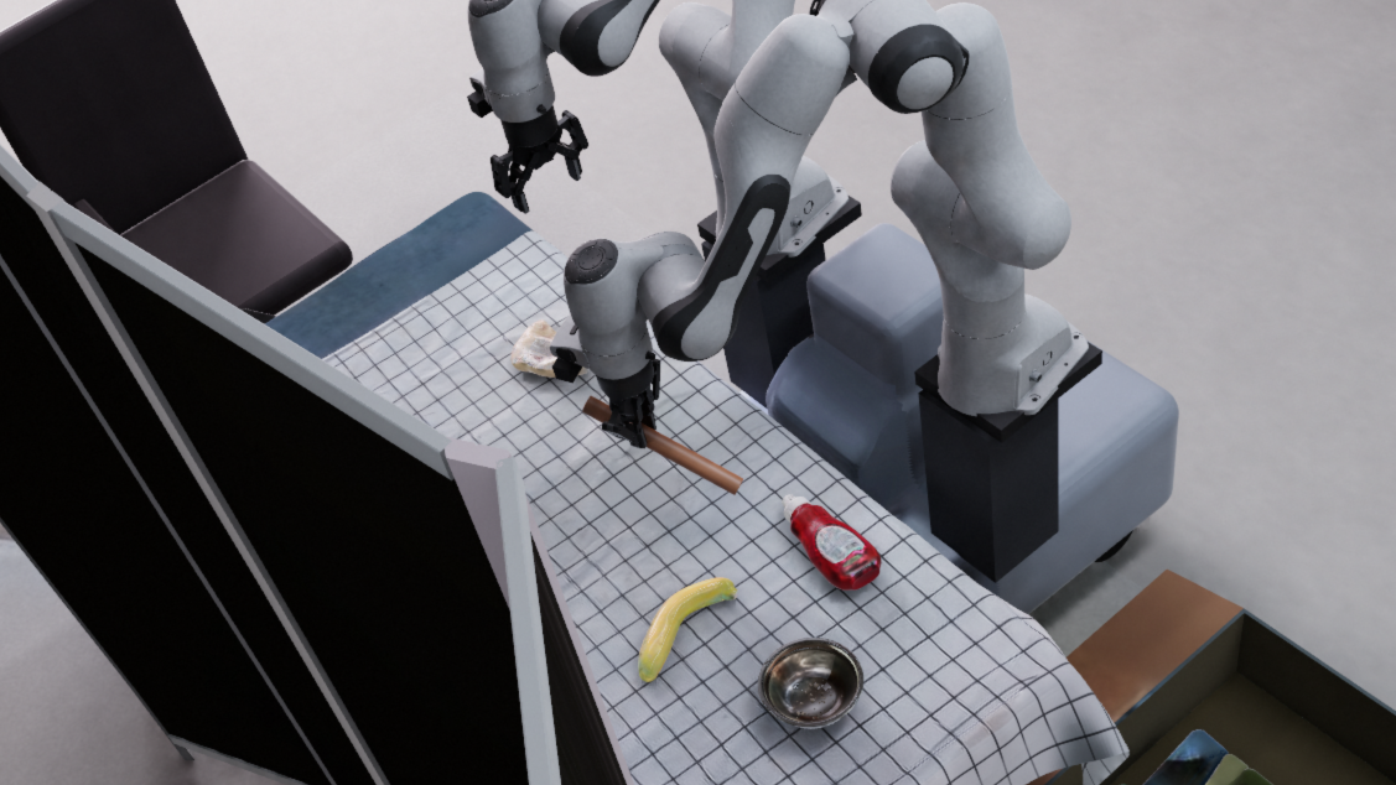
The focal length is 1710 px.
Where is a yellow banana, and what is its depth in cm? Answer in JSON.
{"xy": [670, 614], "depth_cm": 229.4}
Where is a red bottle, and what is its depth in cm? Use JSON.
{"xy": [831, 541], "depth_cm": 228.6}
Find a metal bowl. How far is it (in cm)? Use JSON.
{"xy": [795, 682], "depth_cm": 220.7}
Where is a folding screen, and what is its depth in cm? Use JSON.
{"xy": [217, 490], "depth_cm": 168.3}
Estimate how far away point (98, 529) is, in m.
2.55
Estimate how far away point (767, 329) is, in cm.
279.1
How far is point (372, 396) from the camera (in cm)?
118.7
